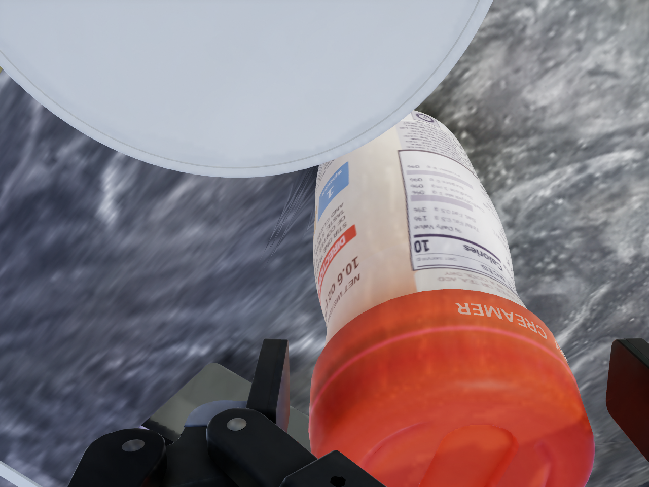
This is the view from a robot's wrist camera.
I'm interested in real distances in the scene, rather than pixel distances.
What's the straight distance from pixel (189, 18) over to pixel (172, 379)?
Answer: roughly 324 mm
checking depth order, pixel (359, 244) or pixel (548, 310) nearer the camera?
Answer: pixel (359, 244)
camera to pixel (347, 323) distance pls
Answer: Maybe 159 mm.
